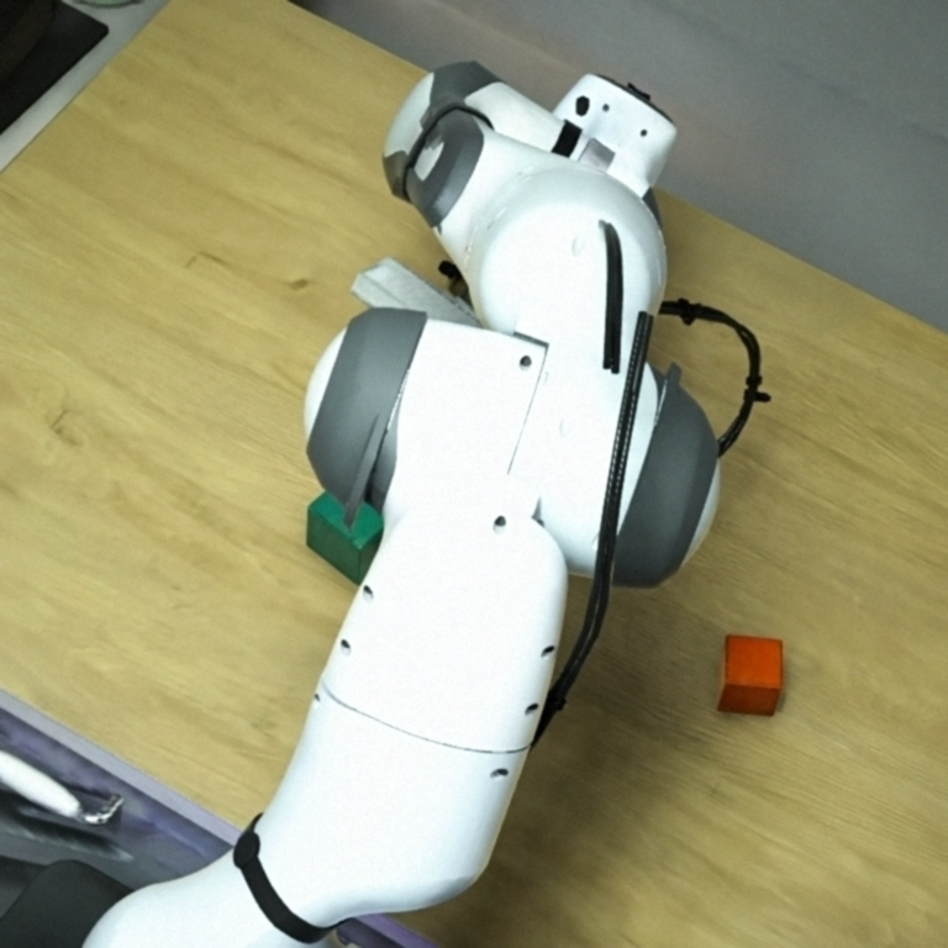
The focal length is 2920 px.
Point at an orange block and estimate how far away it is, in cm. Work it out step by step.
Position in the image: (740, 691)
Endpoints: (746, 714), (753, 637)
Apparent size = √((753 − 746)² + (714 − 637)²) = 77 px
Physical size ≈ 5.4 cm
Distance from the camera = focal length × physical size ÷ apparent size = 2920 × 5.4 ÷ 77 = 204.8 cm
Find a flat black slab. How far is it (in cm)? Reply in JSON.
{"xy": [43, 56], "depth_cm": 252.2}
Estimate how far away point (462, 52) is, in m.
2.815
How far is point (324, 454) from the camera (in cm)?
148.5
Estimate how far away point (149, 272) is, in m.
2.177
